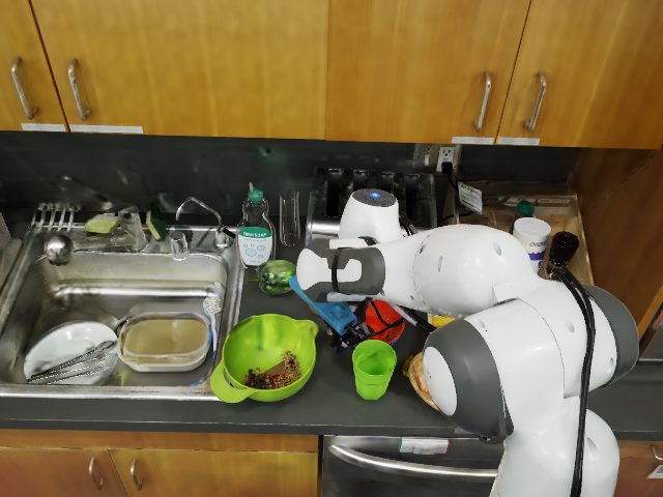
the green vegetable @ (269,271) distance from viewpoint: 150 cm
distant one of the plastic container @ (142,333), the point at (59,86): the plastic container @ (142,333)
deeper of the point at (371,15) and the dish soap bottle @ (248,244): the dish soap bottle @ (248,244)
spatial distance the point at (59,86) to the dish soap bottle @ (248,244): 55 cm
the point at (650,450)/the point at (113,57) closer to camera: the point at (113,57)
